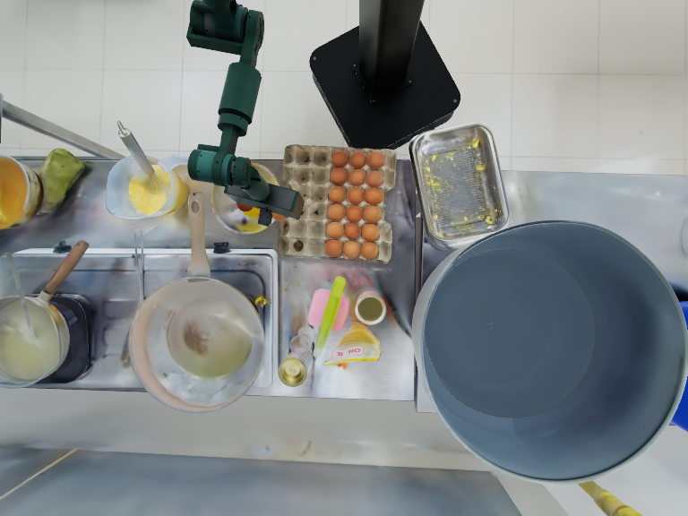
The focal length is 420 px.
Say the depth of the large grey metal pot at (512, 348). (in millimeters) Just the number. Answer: 1120
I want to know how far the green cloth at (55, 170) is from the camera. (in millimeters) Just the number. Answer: 1159
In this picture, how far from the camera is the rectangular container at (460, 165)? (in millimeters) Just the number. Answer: 1129
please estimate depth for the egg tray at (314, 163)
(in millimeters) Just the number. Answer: 1111
